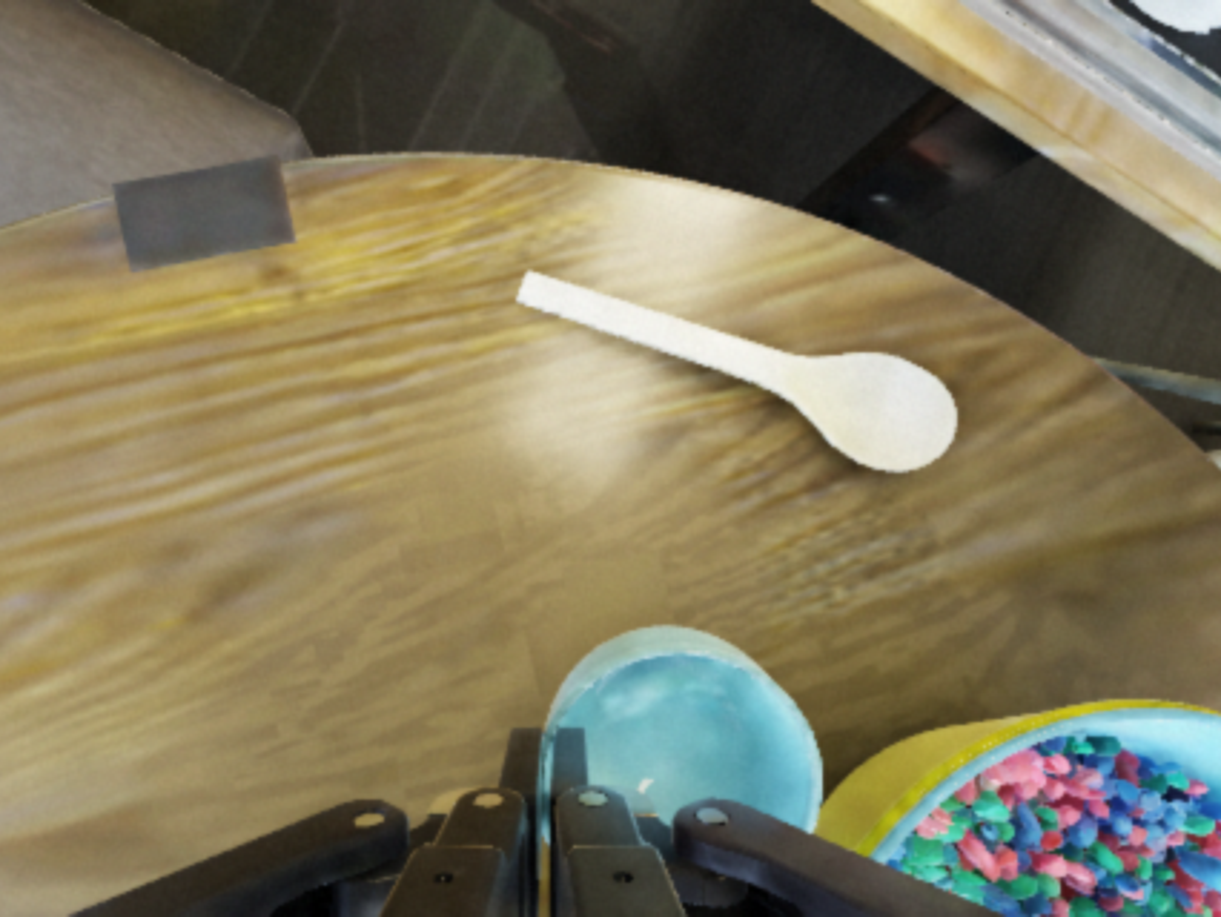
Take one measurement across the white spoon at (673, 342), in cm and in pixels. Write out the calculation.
True size ~ 14.7 cm
Opposite edges: (519, 291), (953, 435)
Apparent size = sqrt((953 - 519)**2 + (435 - 291)**2) = 457 px
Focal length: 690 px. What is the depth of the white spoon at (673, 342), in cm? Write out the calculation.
Distance = focal length * true size / apparent size = 690 * 14.7 / 457 = 22.2 cm
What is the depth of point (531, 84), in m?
1.286
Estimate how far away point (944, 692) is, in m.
0.231
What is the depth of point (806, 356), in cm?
23.0
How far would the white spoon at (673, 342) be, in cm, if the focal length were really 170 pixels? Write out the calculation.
Distance = focal length * true size / apparent size = 170 * 14.7 / 457 = 5.5 cm
